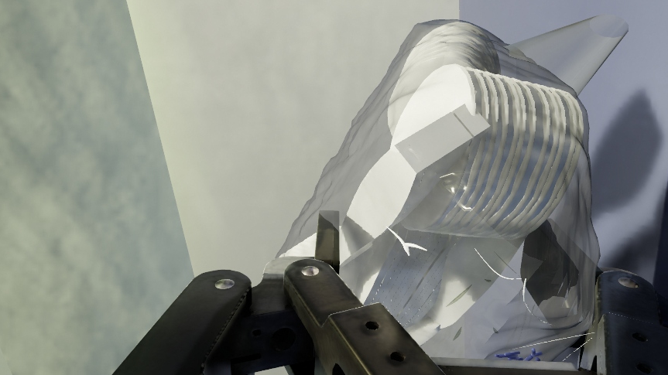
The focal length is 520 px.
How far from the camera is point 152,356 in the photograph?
3.54 inches

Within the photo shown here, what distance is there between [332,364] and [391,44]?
38.4 centimetres

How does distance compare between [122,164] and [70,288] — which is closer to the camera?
[70,288]

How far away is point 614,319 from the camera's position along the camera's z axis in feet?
0.32

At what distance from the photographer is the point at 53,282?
10.45 inches

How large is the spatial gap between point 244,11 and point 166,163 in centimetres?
15.5

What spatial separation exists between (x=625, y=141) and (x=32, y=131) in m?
0.28

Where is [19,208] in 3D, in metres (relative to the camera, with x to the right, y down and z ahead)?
(-0.149, 0.010, 0.244)

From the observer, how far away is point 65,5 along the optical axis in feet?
1.03

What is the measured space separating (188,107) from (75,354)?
0.783 ft

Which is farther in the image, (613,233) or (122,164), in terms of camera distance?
(122,164)

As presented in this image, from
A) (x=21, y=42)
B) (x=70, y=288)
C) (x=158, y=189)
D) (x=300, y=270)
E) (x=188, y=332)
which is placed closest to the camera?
(x=188, y=332)

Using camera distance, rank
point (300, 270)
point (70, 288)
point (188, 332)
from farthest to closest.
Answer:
point (70, 288)
point (300, 270)
point (188, 332)

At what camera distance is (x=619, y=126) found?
0.22m

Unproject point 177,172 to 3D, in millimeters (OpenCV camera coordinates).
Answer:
(-145, -14, 478)

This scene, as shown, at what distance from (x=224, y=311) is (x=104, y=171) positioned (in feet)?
0.90

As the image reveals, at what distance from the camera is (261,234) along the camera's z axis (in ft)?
1.67

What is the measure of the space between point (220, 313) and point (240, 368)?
0.062 ft

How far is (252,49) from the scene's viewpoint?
43.9 centimetres

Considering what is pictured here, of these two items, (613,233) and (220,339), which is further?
(613,233)

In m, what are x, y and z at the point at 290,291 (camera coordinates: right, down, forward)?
(-0.010, 0.023, 0.114)

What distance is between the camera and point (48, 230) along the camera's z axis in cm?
26.6

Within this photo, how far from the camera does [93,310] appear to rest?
30.5cm
